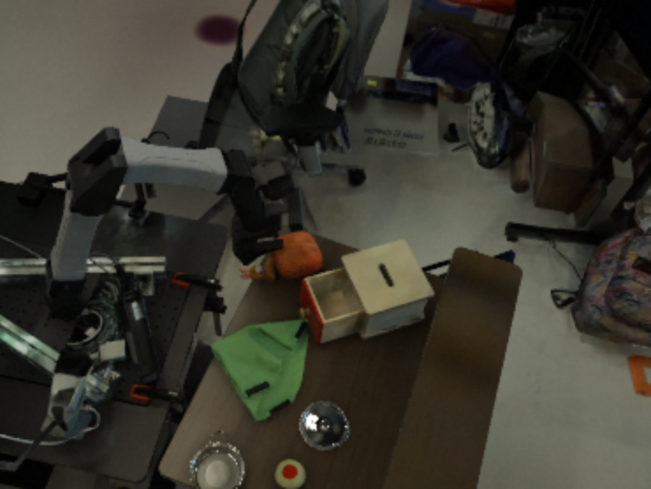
Which of the rucksack located at (299, 29) and the wooden box located at (382, 285) is the camera farther from?
Answer: the rucksack
Which of the silver pot lid located at (322, 430) and point (340, 189) is the camera farther from?
Answer: point (340, 189)
Which of point (597, 396) and the green cloth located at (256, 361) is the camera farther from?
Answer: point (597, 396)
Which of point (322, 94) and point (451, 227) is the camera farther from?
Answer: point (451, 227)
Which of point (442, 328) and point (366, 204) is the camera farther from?
Answer: point (366, 204)
is point (467, 132) further away than 1.5 m from cam
(yes/no)
Answer: yes
